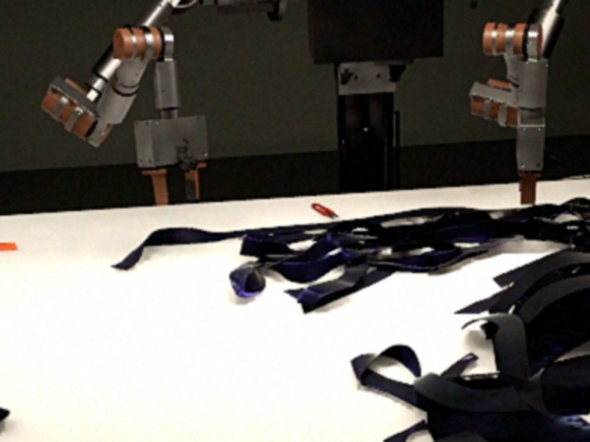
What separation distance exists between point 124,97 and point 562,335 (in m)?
0.93

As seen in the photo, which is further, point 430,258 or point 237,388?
point 430,258

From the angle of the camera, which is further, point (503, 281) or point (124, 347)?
point (503, 281)

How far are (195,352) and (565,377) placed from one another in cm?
56.9

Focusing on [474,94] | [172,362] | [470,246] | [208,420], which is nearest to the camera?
[208,420]

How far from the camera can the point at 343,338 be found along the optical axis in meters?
1.65

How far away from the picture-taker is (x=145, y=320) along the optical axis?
1.74 m

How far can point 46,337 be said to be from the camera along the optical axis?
169.9 centimetres

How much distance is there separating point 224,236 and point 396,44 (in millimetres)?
584

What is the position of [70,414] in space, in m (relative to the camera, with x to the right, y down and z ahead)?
(-0.326, 0.280, 1.458)

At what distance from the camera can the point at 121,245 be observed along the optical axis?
2085 millimetres

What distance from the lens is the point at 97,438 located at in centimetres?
139.4

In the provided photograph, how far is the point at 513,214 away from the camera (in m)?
2.10

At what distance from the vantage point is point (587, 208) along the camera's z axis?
6.881 feet

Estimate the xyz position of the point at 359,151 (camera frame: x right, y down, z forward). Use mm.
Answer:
(167, -178, 2655)

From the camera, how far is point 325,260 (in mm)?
1846

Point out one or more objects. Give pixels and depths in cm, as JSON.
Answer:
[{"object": "dark strap", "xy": [133, 257], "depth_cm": 199.7}]

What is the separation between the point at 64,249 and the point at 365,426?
36.04 inches
